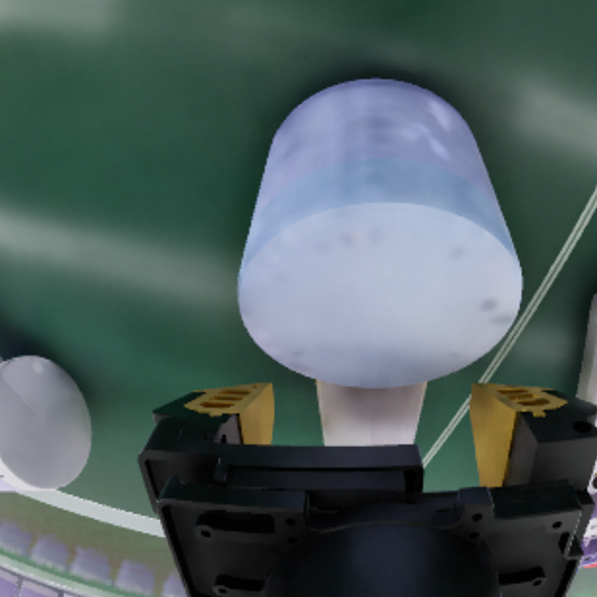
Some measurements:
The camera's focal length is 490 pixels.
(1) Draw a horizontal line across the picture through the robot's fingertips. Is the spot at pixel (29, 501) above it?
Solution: no
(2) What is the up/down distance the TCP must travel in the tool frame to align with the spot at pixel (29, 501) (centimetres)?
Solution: 21.3 centimetres down
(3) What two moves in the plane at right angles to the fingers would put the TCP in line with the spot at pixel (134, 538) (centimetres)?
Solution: 21.9 centimetres left / 25.1 centimetres down
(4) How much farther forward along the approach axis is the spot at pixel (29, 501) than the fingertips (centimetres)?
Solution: 11.3 centimetres
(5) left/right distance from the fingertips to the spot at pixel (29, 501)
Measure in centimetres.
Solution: 32.0 centimetres left
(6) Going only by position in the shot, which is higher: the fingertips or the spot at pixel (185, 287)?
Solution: the spot at pixel (185, 287)
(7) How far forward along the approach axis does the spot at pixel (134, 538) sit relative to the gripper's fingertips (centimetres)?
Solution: 12.9 centimetres
